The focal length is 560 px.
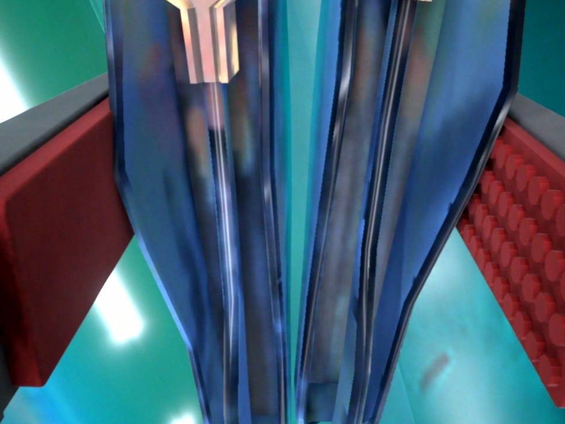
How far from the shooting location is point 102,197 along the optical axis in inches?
2.94

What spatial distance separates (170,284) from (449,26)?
63mm

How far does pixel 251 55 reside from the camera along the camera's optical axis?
9.8 centimetres

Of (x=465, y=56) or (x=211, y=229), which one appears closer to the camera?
(x=465, y=56)

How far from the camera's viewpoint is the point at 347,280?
0.114 metres

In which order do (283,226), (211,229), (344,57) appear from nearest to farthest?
(344,57), (283,226), (211,229)

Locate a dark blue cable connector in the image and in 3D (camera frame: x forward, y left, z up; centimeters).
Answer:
(390,83), at (8.7, -1.7, 2.0)

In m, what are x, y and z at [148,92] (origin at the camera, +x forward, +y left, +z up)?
(0.088, 0.021, 0.019)

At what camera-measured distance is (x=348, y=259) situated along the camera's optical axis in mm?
112

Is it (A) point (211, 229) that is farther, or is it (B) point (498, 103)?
(A) point (211, 229)

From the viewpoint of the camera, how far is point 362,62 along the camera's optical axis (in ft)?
0.316

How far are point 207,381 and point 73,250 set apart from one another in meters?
0.061

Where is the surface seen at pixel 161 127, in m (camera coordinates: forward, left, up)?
(0.094, 0.020, 0.014)

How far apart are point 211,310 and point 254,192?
0.096ft

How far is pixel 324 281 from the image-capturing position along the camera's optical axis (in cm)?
11.4

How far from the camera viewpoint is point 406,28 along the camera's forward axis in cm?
8.4

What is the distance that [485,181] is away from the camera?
78 millimetres

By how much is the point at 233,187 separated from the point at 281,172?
1.5 centimetres
